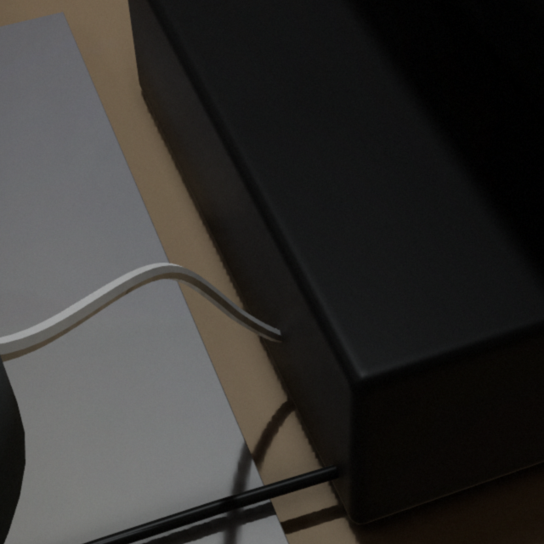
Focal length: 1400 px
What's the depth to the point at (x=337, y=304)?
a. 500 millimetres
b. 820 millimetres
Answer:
a. 500 millimetres
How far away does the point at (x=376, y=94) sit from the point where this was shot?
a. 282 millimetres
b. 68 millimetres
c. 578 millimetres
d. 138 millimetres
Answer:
c. 578 millimetres
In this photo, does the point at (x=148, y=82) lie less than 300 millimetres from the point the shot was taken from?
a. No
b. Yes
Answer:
a. No
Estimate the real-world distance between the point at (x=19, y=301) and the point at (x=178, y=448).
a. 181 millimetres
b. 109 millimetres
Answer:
b. 109 millimetres
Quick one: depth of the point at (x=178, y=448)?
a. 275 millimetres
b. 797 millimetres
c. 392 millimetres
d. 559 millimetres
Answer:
d. 559 millimetres
